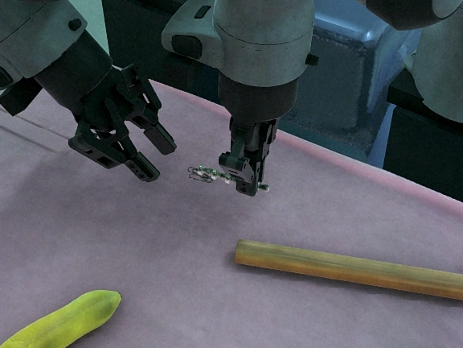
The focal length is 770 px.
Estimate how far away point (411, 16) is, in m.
0.62
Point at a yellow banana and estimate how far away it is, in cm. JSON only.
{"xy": [69, 318], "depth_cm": 73.3}
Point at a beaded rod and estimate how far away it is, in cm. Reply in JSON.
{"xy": [220, 176], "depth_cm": 83.5}
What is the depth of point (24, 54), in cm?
77.3
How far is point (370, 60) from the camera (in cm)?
107.7
